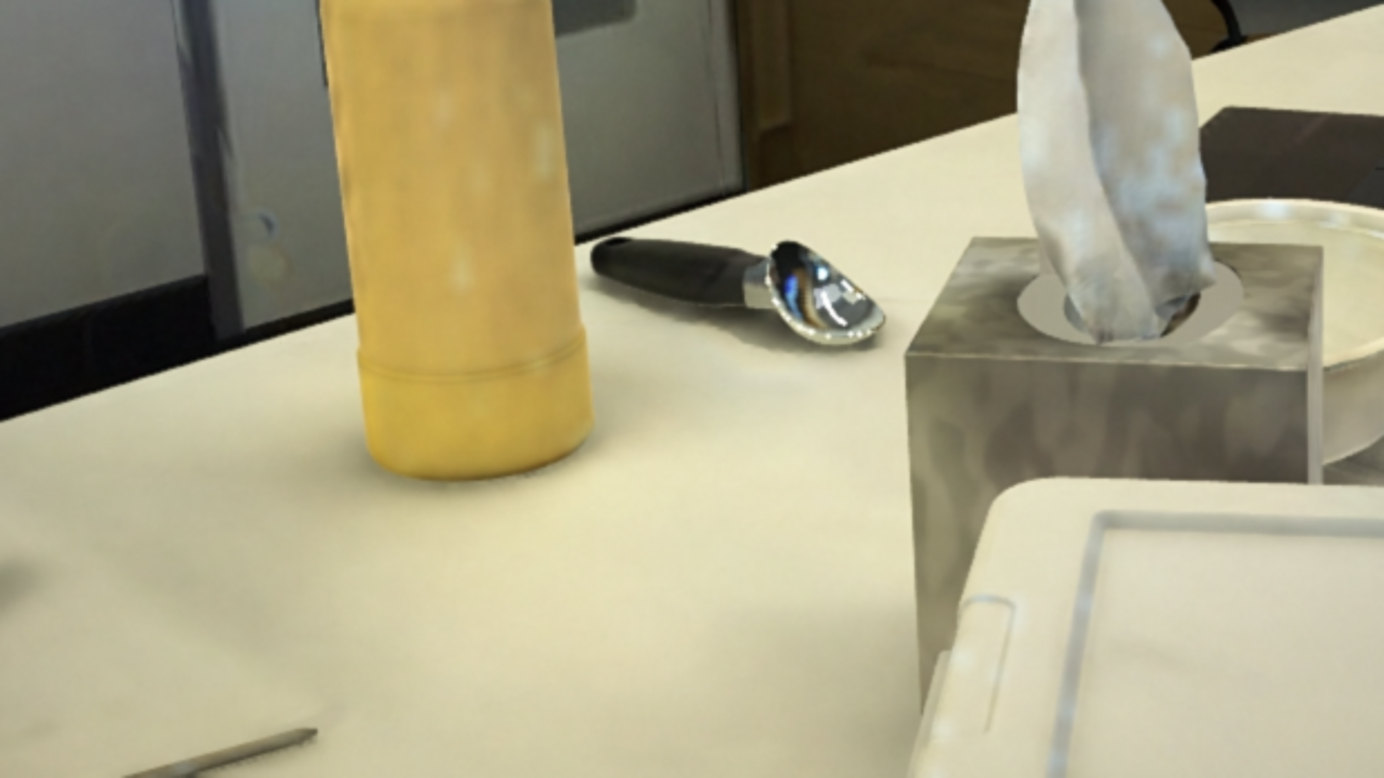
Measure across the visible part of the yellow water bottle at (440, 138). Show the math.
Real size ≈ 8.8 cm
Edge pixels: (335, 142), (563, 135)
Size in pixels = √((563 − 335)² + (142 − 135)²) = 228 px
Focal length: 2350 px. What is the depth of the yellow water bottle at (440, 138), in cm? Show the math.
Distance = focal length × real size ÷ size in pixels = 2350 × 8.8 ÷ 228 = 90.7 cm
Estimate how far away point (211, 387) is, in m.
1.038
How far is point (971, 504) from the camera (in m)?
0.674
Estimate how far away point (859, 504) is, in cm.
88.0
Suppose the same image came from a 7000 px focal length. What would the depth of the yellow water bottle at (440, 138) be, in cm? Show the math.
Distance = focal length × real size ÷ size in pixels = 7000 × 8.8 ÷ 228 = 270.2 cm
